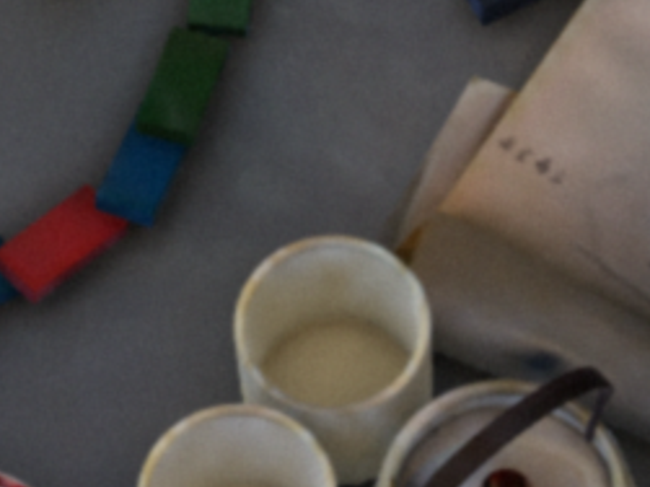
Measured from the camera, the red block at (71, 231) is 1.90m away.
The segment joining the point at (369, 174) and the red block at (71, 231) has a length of 0.10m.
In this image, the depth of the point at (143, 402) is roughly 1.89m.
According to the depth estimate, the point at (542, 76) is 1.93m from the camera.
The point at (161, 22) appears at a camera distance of 1.95m.
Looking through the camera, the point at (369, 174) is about 1.92m away.
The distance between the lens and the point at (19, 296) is 1.91m.
